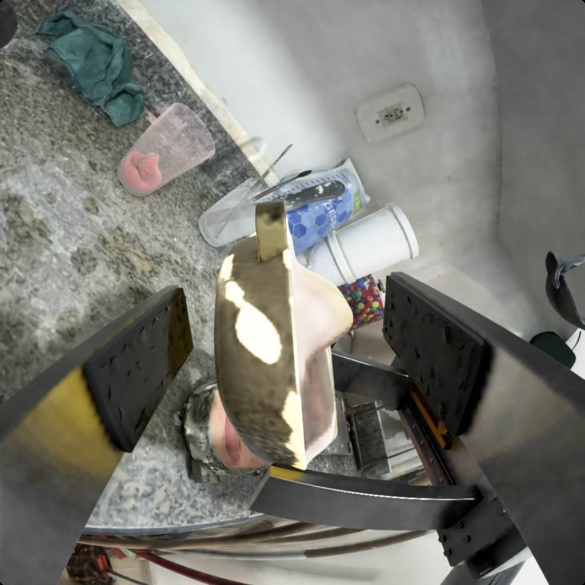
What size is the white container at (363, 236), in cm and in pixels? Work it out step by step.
Real size ≈ 10.7 cm
Edges: (362, 217), (384, 268)
Size in pixels = sqrt((384 - 362)^2 + (268 - 217)^2) = 56 px
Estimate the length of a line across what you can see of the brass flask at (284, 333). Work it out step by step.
Real size ≈ 2.8 cm
Edges: (214, 324), (336, 341)
Size in pixels = sqrt((336 - 214)^2 + (341 - 324)^2) = 123 px
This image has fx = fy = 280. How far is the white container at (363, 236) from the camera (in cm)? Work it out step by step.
Depth = focal length * real size / size in pixels = 280 * 10.7 / 56 = 53.5 cm
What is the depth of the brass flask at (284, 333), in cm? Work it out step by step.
Depth = focal length * real size / size in pixels = 280 * 2.8 / 123 = 6.4 cm
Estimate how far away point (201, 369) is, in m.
0.27
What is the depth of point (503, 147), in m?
0.45
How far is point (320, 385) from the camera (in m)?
0.07
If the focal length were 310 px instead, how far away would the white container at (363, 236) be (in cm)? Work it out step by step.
Depth = focal length * real size / size in pixels = 310 * 10.7 / 56 = 59.2 cm
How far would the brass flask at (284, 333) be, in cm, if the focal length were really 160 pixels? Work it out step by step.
Depth = focal length * real size / size in pixels = 160 * 2.8 / 123 = 3.6 cm
